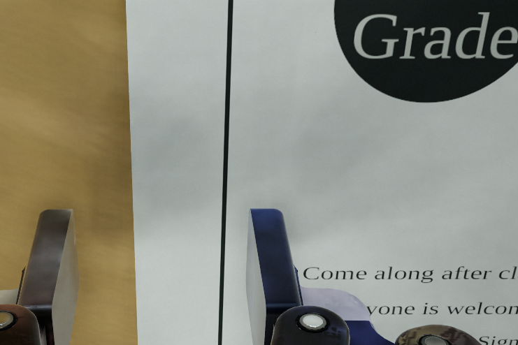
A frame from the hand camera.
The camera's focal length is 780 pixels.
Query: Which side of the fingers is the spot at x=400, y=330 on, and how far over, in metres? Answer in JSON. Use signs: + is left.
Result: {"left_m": -0.061}
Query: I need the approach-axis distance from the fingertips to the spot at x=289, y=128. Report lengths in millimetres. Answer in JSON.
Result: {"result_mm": 12}
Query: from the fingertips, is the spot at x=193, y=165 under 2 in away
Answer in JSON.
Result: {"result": true}
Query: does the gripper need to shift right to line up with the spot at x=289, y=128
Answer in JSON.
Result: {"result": true}
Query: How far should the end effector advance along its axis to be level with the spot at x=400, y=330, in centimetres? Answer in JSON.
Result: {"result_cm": 1.3}
